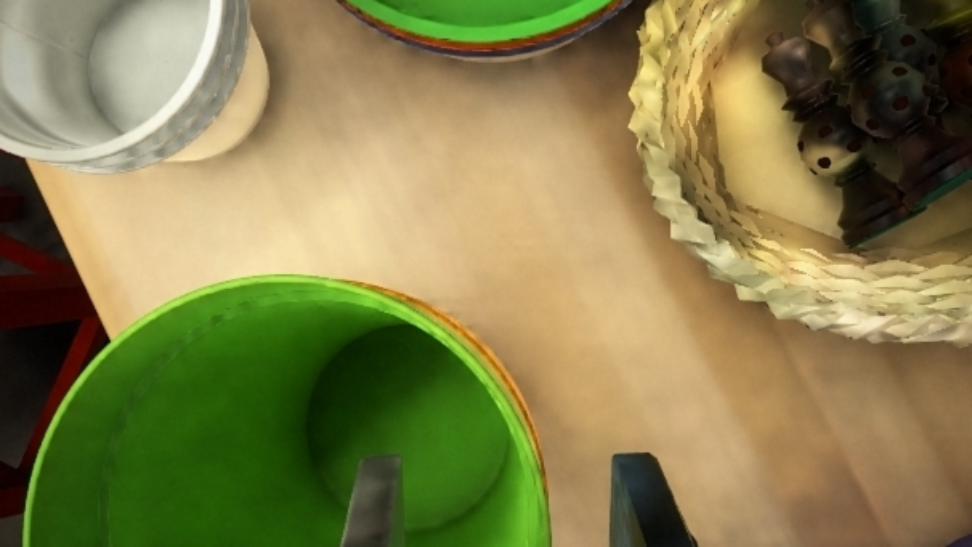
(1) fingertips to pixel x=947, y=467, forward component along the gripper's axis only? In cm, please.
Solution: That'd be 15.7 cm.
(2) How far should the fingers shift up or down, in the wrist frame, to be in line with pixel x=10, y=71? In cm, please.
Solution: That's 5.3 cm up, gripper frame.
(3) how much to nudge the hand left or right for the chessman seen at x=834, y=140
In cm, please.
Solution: About 10.7 cm to the right.
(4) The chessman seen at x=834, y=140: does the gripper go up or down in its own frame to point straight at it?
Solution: Move the gripper up.
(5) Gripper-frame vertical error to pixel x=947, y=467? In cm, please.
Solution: It's 7.4 cm down in the gripper's frame.
